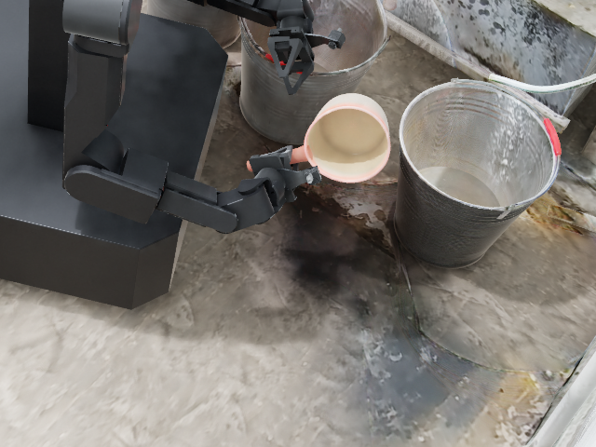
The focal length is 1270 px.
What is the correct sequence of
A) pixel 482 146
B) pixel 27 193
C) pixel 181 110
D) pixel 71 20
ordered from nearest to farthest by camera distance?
pixel 71 20 → pixel 27 193 → pixel 181 110 → pixel 482 146

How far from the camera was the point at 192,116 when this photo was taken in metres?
2.580

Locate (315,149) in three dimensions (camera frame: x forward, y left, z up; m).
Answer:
(2.494, -0.034, 0.145)

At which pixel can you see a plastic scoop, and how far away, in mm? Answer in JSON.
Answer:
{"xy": [362, 132], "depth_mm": 2518}

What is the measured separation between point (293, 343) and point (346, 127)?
0.455m

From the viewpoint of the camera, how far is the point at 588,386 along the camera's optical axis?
211.8 cm

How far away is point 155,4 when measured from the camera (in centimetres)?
294.7

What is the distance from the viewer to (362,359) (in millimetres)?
2608

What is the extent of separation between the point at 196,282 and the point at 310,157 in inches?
15.30

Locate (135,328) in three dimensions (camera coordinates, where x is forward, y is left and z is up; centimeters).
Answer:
(255.4, 32.6, -21.0)

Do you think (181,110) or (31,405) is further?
(181,110)

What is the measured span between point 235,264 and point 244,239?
0.070 metres

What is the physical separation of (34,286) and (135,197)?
388mm

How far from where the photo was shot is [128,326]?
2554mm

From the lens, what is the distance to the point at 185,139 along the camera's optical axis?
8.339 feet

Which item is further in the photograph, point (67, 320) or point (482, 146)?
point (482, 146)

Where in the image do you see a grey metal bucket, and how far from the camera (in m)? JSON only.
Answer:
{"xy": [462, 143], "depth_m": 2.815}

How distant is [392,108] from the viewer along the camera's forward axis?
304.1 centimetres

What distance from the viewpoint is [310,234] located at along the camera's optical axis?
9.098 ft
